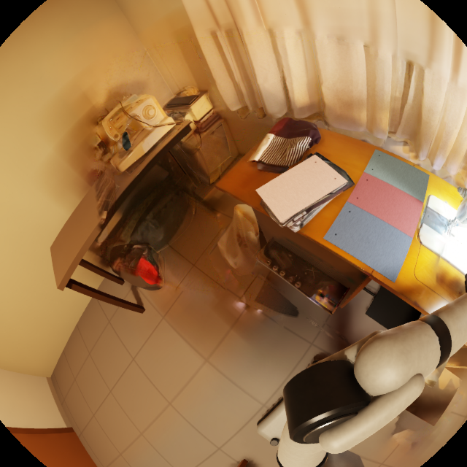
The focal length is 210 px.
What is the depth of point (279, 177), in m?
0.57
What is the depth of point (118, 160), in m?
0.88
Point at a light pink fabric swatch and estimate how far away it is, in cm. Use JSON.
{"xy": [278, 194], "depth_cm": 54.2}
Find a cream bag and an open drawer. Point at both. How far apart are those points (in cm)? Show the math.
Cream bag: pixel (238, 256), depth ≈ 88.1 cm
Open drawer: pixel (330, 290), depth ≈ 67.3 cm
Difference across the image ≈ 35.2 cm
Depth difference = 88.1 - 67.3 = 20.8 cm
Total distance = √(difference across the image² + depth difference²) = √(35.2² + 20.8²) = 40.9 cm
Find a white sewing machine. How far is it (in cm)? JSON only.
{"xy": [125, 155], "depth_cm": 87.6}
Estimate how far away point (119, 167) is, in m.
0.87
